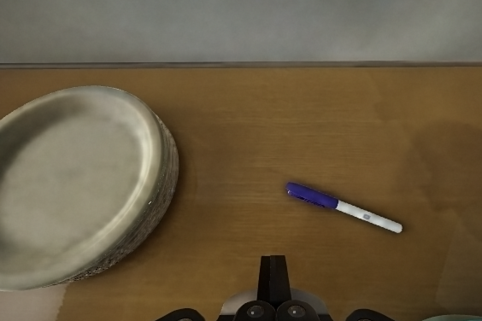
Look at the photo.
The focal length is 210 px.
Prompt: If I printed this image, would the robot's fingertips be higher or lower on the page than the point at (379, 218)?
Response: Lower

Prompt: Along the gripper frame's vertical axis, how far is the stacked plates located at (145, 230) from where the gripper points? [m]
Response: 0.014 m down

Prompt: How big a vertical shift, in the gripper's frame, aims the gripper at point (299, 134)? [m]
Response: 0.099 m up

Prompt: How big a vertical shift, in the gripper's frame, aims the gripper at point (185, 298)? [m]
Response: 0.086 m down

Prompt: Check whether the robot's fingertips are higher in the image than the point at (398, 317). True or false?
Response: True

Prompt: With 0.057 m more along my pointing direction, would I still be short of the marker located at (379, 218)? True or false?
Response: True

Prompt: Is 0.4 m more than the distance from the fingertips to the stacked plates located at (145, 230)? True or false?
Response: True

